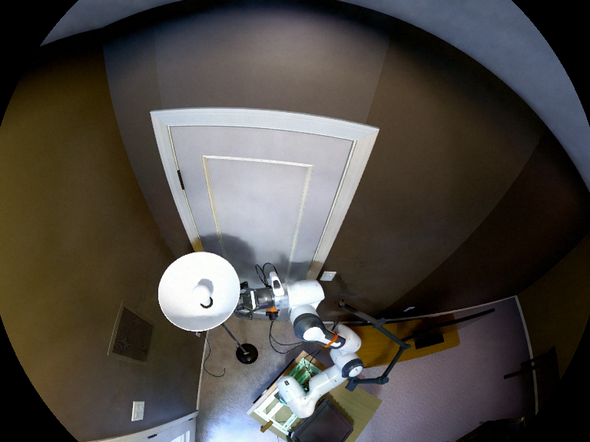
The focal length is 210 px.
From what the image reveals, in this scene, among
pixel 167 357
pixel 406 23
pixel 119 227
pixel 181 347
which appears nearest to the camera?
pixel 406 23

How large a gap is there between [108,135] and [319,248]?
1041 mm

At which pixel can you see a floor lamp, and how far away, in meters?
(205,276), 0.653 meters

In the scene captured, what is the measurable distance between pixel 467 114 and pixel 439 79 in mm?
174

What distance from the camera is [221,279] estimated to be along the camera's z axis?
2.121 ft

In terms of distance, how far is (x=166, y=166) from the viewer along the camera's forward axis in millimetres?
685

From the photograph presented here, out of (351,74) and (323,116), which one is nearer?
(351,74)

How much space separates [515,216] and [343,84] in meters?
1.33

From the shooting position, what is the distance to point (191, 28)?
0.35 metres

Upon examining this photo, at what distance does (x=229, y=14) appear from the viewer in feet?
1.10

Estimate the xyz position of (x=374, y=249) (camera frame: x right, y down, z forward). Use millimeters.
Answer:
(414, 146, 1053)

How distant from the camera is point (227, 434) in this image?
1213mm

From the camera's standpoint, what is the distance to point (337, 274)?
126.3 centimetres

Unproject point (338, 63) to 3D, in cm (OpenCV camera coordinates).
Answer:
(11.3, -41.0, 44.1)

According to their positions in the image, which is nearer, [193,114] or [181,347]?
[193,114]

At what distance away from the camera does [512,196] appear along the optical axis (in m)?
0.71

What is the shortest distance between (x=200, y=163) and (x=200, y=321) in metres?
0.53

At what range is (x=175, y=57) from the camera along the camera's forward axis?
405mm
